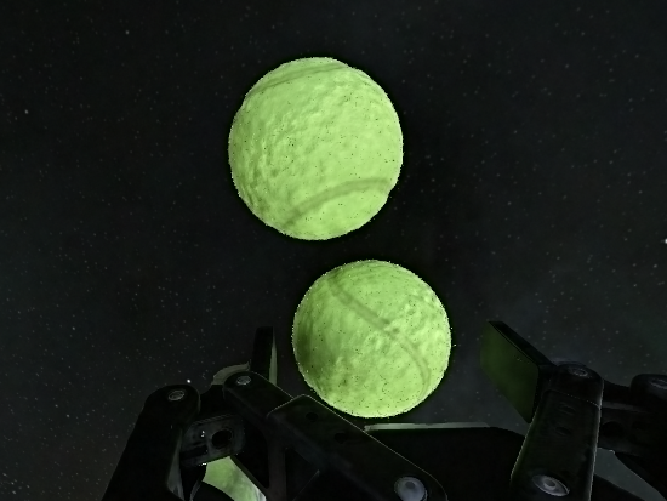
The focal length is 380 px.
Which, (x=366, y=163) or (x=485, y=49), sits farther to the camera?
(x=485, y=49)

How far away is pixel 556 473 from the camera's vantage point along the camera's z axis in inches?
2.85

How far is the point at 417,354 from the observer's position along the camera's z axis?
0.141m

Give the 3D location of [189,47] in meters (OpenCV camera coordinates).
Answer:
(-0.070, -0.096, 0.183)

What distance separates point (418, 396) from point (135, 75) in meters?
0.199

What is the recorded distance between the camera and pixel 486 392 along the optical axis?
0.208 meters

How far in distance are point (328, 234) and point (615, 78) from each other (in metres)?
0.138

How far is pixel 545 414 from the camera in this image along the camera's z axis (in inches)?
3.54

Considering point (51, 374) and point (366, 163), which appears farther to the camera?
point (51, 374)

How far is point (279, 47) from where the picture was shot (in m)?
0.181

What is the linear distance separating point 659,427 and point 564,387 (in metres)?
0.028

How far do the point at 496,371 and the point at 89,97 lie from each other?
0.231 meters

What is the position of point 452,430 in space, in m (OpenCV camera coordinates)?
(0.029, 0.044, 0.094)

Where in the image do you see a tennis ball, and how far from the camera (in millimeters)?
[345,319], 141 millimeters

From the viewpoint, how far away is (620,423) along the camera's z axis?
4.39 inches

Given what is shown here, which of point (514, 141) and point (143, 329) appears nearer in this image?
point (514, 141)

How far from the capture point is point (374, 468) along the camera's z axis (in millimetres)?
72

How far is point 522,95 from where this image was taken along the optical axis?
17.7 centimetres
